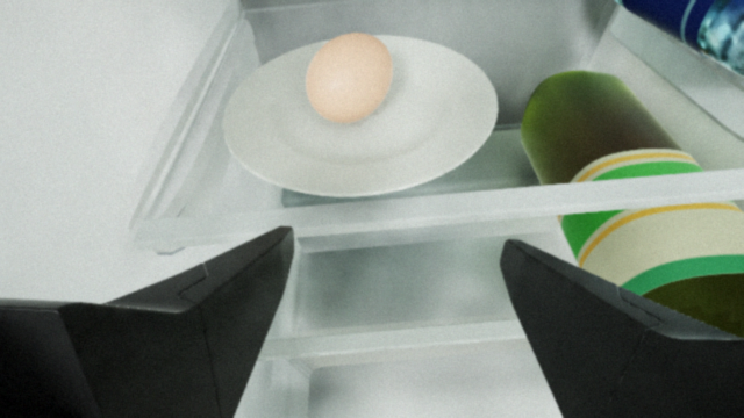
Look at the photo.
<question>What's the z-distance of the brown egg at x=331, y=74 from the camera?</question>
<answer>15.8 cm or so.</answer>
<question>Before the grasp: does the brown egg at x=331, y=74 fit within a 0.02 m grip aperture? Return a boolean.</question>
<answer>False</answer>
